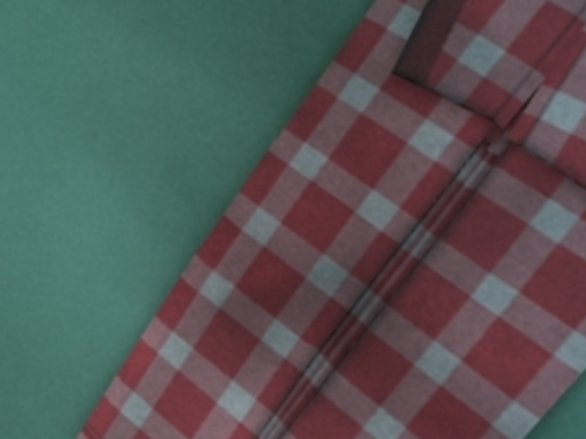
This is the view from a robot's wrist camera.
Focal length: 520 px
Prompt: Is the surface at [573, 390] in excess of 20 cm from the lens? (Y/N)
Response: Y

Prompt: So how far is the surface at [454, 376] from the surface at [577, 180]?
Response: About 10.0 cm

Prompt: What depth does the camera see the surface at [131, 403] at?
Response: About 27.8 cm

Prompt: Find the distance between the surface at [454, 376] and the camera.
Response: About 25.4 cm

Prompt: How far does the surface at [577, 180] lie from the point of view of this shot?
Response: About 24.1 cm

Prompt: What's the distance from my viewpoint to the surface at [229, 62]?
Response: About 27.5 cm

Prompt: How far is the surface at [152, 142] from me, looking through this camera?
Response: About 28.2 cm

